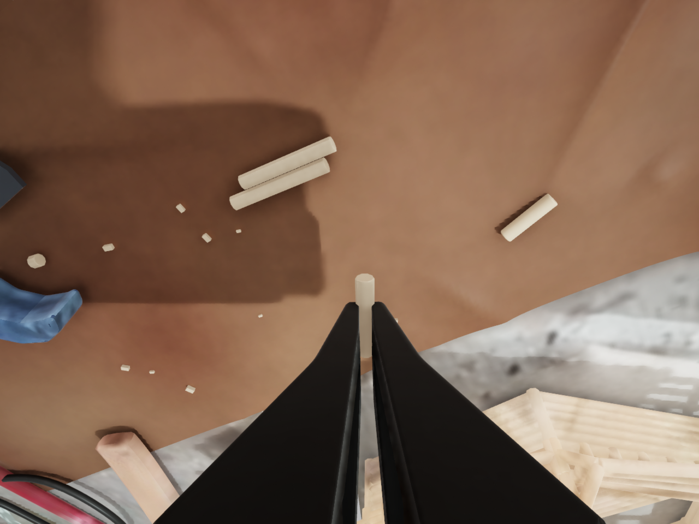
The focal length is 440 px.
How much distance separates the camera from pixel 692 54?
0.11m

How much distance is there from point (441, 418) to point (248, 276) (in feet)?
0.36

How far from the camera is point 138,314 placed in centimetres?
17.1

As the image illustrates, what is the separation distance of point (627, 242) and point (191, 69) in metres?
0.14

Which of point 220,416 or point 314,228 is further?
point 220,416

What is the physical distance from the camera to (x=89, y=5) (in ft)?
0.36

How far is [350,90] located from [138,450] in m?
0.19

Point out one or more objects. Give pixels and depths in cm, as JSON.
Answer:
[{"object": "blue pipe cutter", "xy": [18, 317], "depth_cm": 15.0}, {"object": "red thin stick", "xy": [34, 495], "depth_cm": 24.8}]

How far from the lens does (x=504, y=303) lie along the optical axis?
0.16 metres

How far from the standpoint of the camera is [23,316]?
151 millimetres

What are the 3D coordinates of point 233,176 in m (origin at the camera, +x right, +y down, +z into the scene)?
(-0.036, -0.027, 0.136)

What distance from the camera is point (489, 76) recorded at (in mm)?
116

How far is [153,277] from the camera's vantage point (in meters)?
0.16

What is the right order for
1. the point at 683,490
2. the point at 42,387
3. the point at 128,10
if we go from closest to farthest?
the point at 128,10 → the point at 683,490 → the point at 42,387

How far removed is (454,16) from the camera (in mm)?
105

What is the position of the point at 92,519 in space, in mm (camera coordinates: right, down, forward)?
(-156, 157, 269)

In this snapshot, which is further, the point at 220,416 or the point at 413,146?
the point at 220,416

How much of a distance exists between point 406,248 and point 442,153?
35mm
